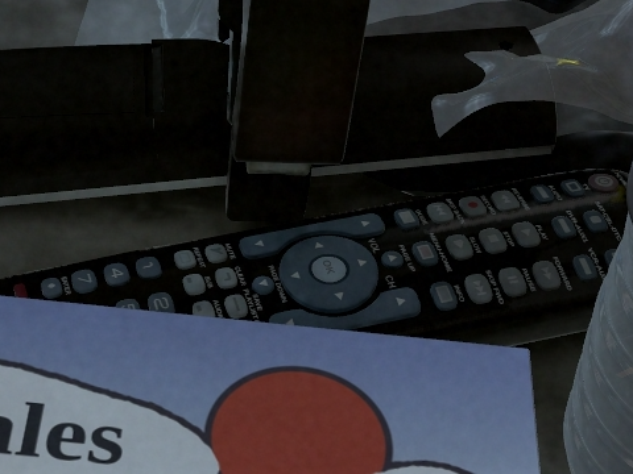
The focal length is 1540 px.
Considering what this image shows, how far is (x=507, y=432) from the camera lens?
21.6cm

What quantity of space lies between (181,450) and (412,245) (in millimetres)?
205

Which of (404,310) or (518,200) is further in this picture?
(518,200)

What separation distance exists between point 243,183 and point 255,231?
0.055 feet

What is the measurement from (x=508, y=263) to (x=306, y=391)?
19.4cm

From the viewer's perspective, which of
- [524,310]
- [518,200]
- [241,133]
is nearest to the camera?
[241,133]

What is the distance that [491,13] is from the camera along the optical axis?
1.708 ft

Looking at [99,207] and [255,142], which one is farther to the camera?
[99,207]

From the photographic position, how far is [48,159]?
16.96 inches

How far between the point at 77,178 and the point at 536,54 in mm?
140

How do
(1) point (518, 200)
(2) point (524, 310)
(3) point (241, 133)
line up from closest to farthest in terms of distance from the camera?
1. (3) point (241, 133)
2. (2) point (524, 310)
3. (1) point (518, 200)

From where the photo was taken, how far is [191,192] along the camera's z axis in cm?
45.4

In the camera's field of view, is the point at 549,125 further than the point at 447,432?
Yes

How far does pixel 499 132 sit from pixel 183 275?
0.339ft

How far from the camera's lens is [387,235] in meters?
0.41

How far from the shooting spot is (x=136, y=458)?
206mm

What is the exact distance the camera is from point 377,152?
1.432 ft

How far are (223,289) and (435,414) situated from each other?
0.589 feet

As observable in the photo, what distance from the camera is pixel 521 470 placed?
0.694ft

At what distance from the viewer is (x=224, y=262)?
0.40 m

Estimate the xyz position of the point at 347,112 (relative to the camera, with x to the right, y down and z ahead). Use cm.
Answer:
(0.7, -3.0, 36.7)

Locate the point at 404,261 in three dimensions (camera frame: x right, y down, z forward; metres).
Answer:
(0.023, 0.006, 0.401)

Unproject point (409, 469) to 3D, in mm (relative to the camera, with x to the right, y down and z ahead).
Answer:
(13, 32, 210)
